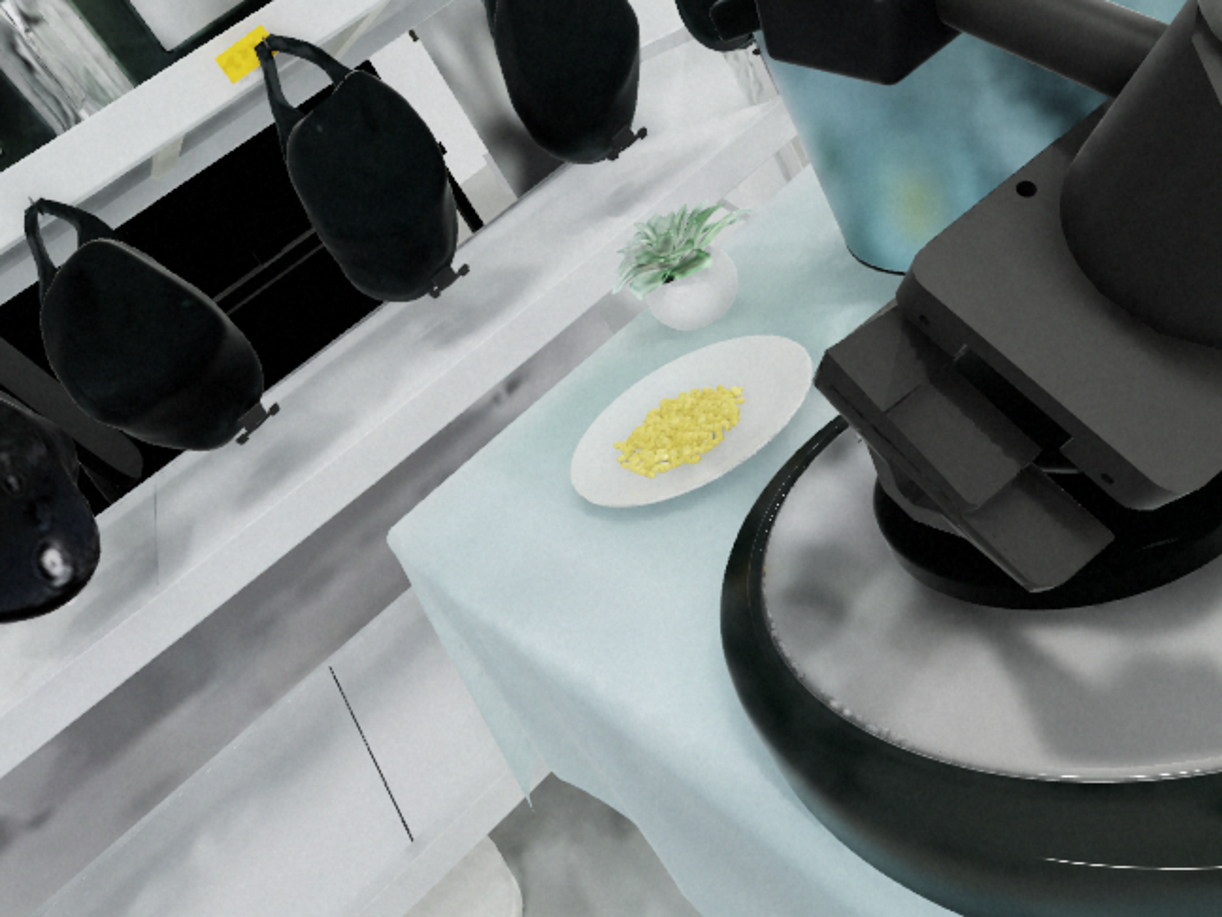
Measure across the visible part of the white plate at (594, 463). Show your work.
True size ~ 15.0 cm
Opposite edges: (573, 487), (808, 356)
Apparent size = sqrt((808 - 573)**2 + (487 - 356)**2) = 269 px
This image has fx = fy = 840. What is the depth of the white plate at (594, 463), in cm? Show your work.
Depth = focal length * true size / apparent size = 840 * 15.0 / 269 = 46.8 cm
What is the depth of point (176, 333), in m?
0.732
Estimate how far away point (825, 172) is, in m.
0.460
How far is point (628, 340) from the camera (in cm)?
67.4
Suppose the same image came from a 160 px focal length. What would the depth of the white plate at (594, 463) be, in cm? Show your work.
Depth = focal length * true size / apparent size = 160 * 15.0 / 269 = 8.9 cm
